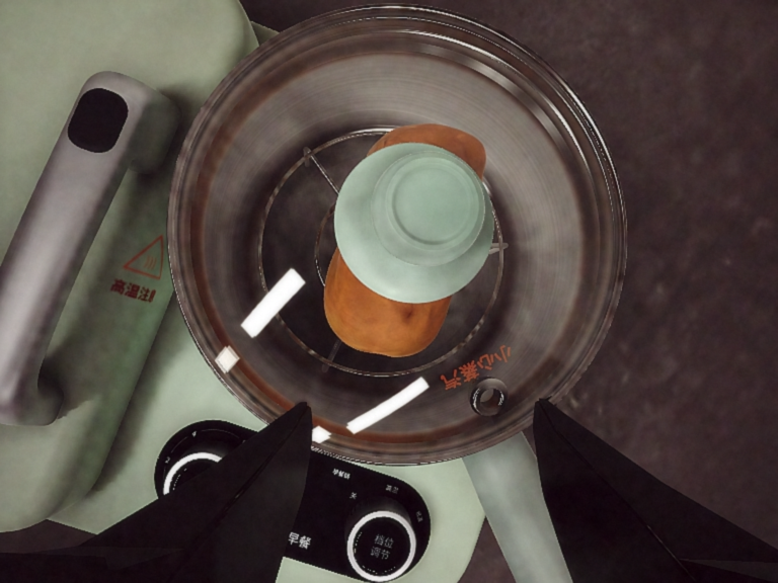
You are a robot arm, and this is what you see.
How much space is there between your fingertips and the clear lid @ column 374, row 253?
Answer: The gap is 2.1 inches.
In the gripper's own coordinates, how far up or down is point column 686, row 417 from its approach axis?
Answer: The gripper's vertical error to point column 686, row 417, expressed in its own frame, is 4.8 inches down.
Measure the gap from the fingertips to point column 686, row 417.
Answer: approx 11.3 inches
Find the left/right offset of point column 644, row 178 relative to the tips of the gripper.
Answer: For point column 644, row 178: 6.0 inches right.
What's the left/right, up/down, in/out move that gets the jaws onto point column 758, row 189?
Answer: Move 9.1 inches right, 0.6 inches up and 10.1 inches forward.
